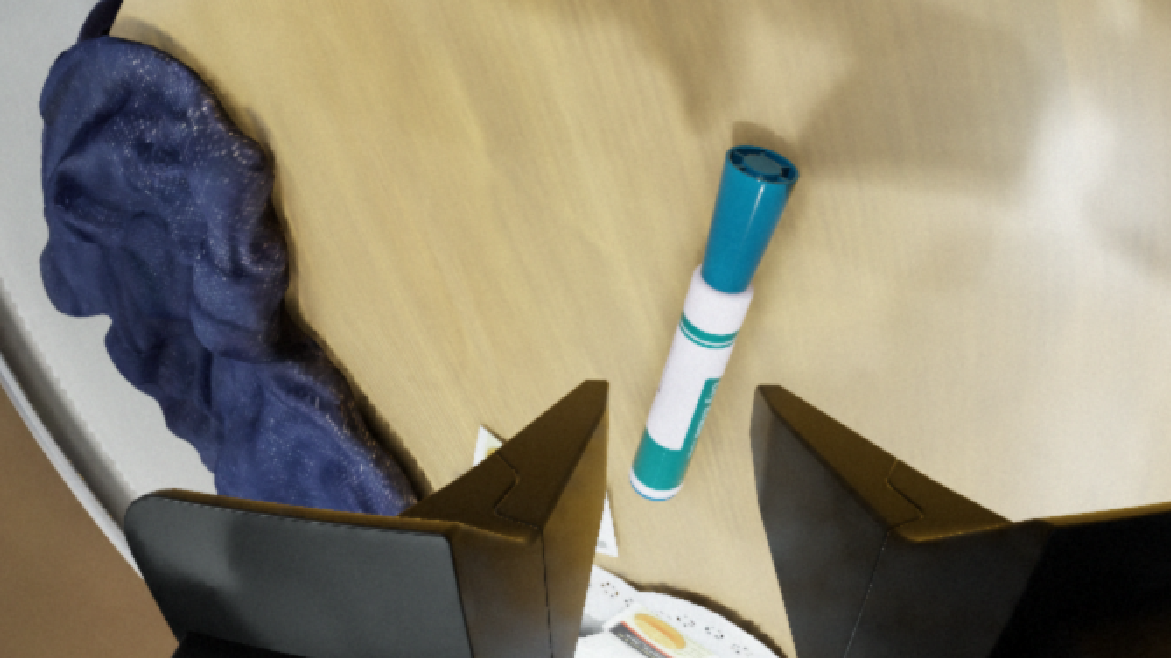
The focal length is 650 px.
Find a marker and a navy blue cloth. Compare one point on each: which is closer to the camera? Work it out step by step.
Marker: at (699, 350), depth: about 17.8 cm
Navy blue cloth: at (186, 314), depth: about 36.4 cm
Depths: 17.8 < 36.4
Closer: marker
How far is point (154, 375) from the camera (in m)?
0.430
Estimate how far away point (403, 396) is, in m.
0.329
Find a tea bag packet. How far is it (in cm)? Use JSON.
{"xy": [641, 636], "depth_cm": 33.9}
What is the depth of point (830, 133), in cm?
14.3
